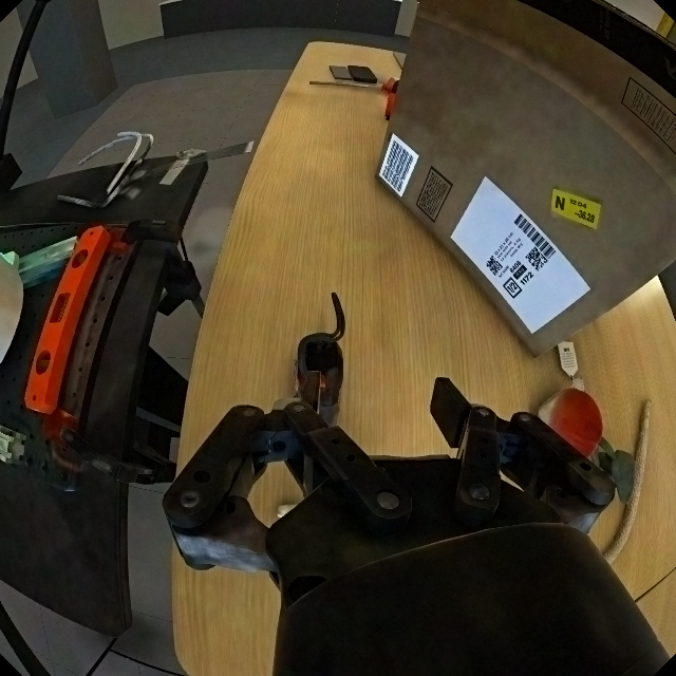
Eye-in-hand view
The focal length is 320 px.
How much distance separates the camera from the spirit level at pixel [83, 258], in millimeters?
254mm.
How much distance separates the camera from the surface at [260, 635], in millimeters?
191mm.
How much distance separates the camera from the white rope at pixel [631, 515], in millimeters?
245mm.
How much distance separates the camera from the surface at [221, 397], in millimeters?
279mm.
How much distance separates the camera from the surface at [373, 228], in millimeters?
384mm.
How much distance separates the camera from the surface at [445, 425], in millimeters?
146mm.
